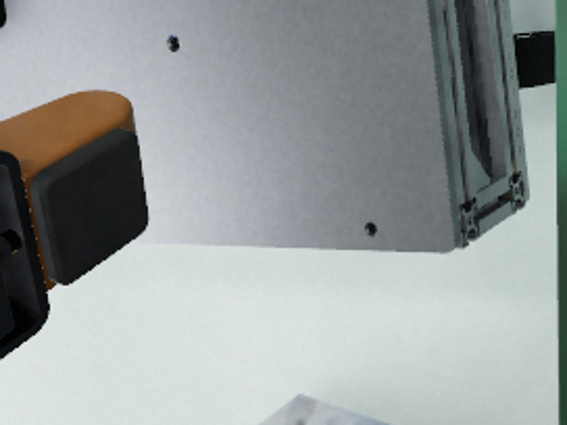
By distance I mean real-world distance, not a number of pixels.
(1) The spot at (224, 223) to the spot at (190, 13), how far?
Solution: In the real scene, the spot at (224, 223) and the spot at (190, 13) are separated by 15.5 centimeters, point to point.
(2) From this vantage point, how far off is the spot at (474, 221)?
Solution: The spot at (474, 221) is at a depth of 56.6 centimeters.
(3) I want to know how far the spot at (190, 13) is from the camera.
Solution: In camera coordinates, the spot at (190, 13) has a depth of 61.7 centimeters.
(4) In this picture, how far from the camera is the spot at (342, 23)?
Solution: The spot at (342, 23) sits 54.4 centimeters from the camera.
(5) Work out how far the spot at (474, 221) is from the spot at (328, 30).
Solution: Measured point to point, the spot at (474, 221) and the spot at (328, 30) are 15.9 centimeters apart.
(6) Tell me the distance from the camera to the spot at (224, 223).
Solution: From the lens, the spot at (224, 223) is about 64.6 centimeters away.
